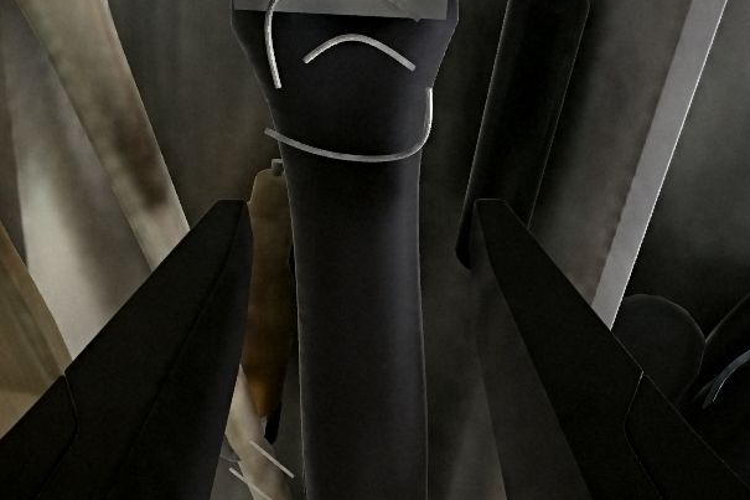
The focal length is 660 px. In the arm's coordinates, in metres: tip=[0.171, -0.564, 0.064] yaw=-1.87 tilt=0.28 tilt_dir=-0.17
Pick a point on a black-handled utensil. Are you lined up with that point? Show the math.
Black-handled utensil: at (350, 45)
Where the gripper would land: (363, 205)
Offset right in the image ~ -0.001 m
Offset up in the image ~ 0.026 m
Image right, in the arm's axes = (cos(yaw), sin(yaw)) = (cos(-1.87), sin(-1.87)) = (-0.295, -0.956)
Image up, in the arm's axes = (-sin(yaw), cos(yaw)) = (0.956, -0.295)
Move = offset right * image right + offset up * image up = -0.001 * (-0.295, -0.956) + 0.026 * (0.956, -0.295) = (0.025, -0.007) m
Goal = tip + move = (0.171, -0.564) + (0.025, -0.007) = (0.196, -0.571) m
Length of the move = sqrt(0.025**2 + (-0.007)**2) = 0.026 m
Lined up (within 0.02 m)? 0.026 >= 0.02, so no
